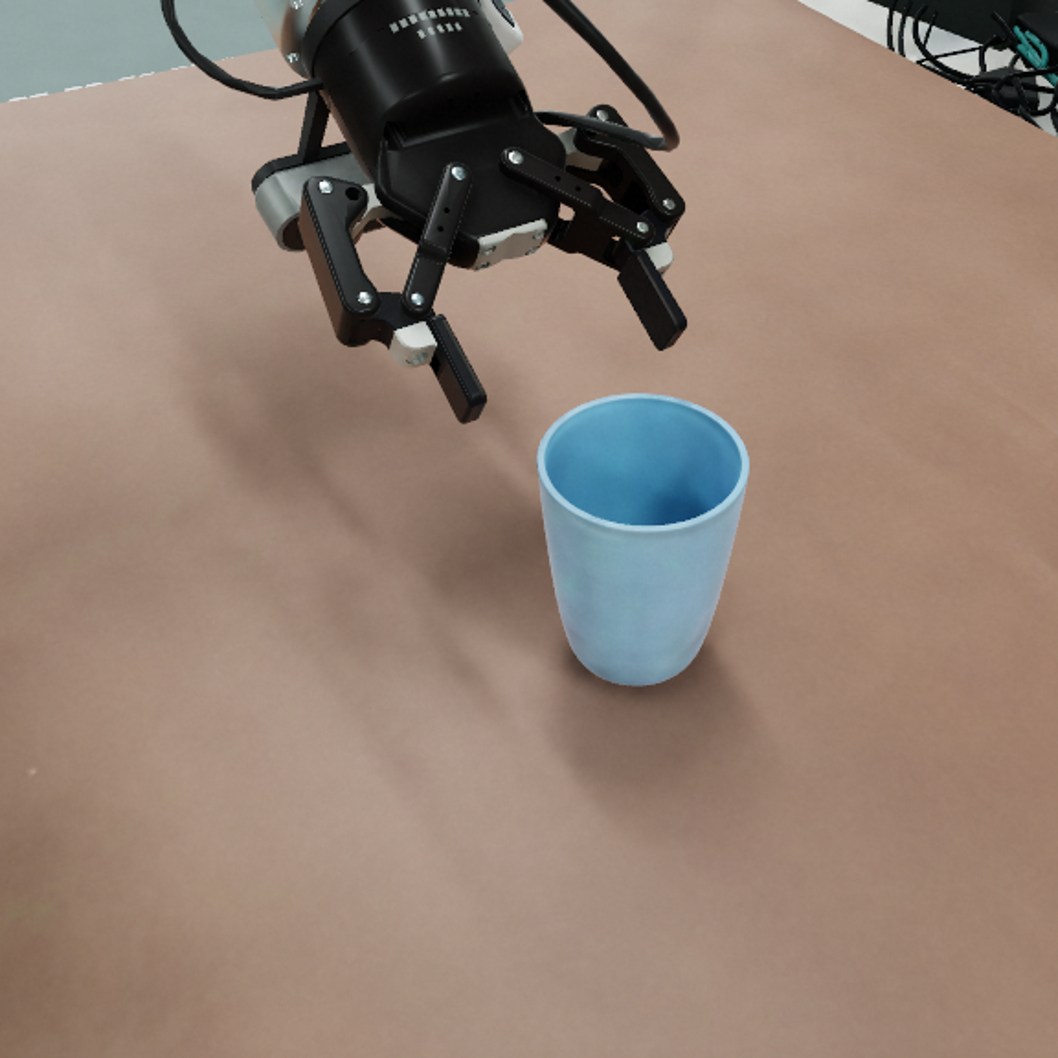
[INFO] the blue cup at [630, 540] camera distance: 41.2 centimetres
[INFO] object width the blue cup at [630, 540]: 7.1 centimetres
[INFO] max dimension of the blue cup at [630, 540]: 11.8 centimetres
